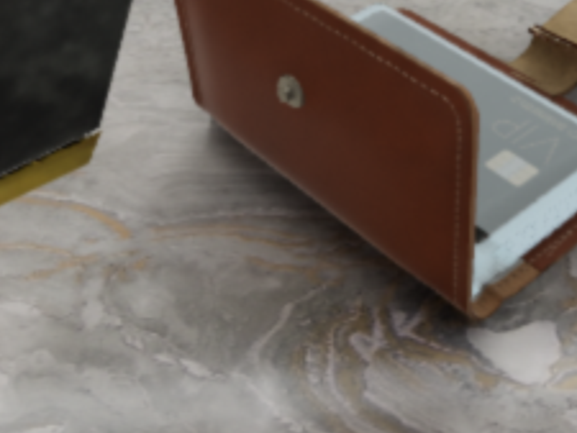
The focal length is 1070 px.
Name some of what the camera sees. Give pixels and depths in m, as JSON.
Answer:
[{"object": "brown card holder", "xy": [309, 75], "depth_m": 0.245}]

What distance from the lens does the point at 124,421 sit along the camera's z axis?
0.248 meters

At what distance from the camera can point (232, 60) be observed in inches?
10.61

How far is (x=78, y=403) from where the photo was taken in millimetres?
252

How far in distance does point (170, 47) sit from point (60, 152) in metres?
0.226

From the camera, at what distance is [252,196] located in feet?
0.977

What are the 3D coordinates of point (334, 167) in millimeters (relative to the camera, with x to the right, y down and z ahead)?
(11, -12, 259)

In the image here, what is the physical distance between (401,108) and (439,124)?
0.40 inches

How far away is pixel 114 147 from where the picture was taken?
1.027ft

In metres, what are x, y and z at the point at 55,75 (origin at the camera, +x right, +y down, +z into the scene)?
(-0.026, -0.016, 0.118)

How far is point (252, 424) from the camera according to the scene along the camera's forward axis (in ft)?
0.811

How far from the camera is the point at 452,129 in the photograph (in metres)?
0.217

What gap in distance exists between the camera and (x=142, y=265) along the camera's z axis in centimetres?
28.1

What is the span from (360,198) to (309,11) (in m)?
0.048

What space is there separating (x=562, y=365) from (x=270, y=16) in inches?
4.18
